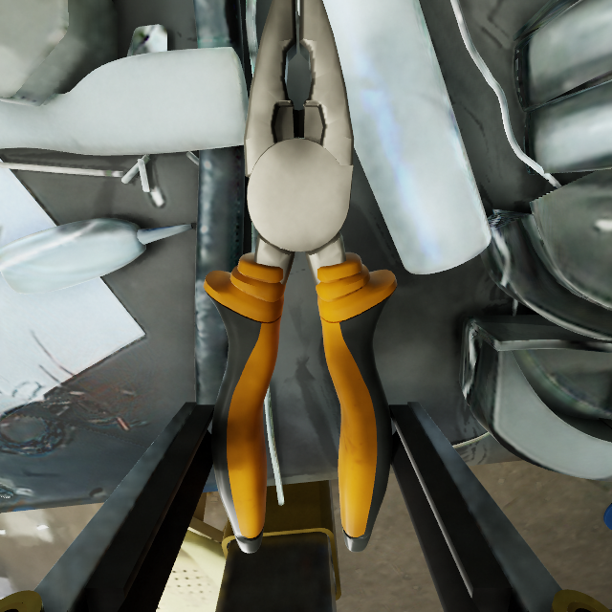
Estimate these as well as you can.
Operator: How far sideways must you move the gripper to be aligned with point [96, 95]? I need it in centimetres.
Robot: left: 7.7 cm
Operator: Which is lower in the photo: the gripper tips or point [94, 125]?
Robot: the gripper tips
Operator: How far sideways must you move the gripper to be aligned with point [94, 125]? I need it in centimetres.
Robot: left: 8.1 cm
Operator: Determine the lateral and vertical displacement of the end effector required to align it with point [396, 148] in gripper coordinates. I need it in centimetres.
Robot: right: 3.4 cm, then up: 10.5 cm
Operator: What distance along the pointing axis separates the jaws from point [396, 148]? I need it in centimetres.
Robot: about 0.7 cm
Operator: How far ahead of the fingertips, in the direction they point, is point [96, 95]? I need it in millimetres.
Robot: about 16 mm
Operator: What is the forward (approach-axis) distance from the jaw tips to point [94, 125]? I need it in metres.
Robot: about 0.018 m
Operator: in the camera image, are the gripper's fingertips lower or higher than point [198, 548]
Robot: higher
